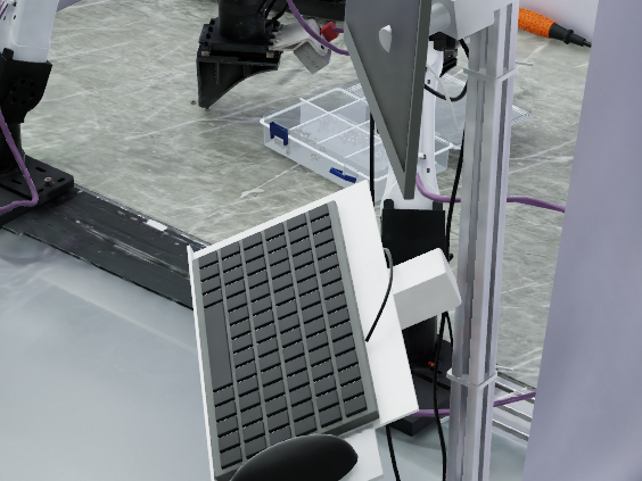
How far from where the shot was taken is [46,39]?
3220 millimetres

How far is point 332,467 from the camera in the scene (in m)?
2.211

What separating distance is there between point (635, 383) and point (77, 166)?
899 millimetres

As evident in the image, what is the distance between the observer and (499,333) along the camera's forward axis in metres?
3.034

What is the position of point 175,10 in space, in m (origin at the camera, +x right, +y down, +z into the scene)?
(-0.192, -0.304, 3.707)

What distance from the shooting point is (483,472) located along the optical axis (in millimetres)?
2606

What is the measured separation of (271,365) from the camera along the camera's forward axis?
236.9 centimetres

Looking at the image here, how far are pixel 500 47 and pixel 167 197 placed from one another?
98.7 cm

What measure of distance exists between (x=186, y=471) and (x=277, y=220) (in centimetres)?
34.3

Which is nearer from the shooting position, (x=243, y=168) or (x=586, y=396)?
(x=586, y=396)

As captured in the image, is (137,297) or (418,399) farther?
(137,297)

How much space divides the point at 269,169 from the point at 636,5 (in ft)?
3.402

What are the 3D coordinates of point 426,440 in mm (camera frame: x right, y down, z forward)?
(107, 204, 2851)

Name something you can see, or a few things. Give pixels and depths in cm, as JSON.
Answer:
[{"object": "orange screwdriver", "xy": [531, 18], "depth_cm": 365.6}, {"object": "computer keyboard", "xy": [252, 287], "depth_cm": 248.8}]

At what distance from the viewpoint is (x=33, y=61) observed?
10.560ft

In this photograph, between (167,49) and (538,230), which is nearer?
(538,230)

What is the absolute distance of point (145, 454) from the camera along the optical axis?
2830 mm

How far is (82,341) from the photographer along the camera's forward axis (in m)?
3.003
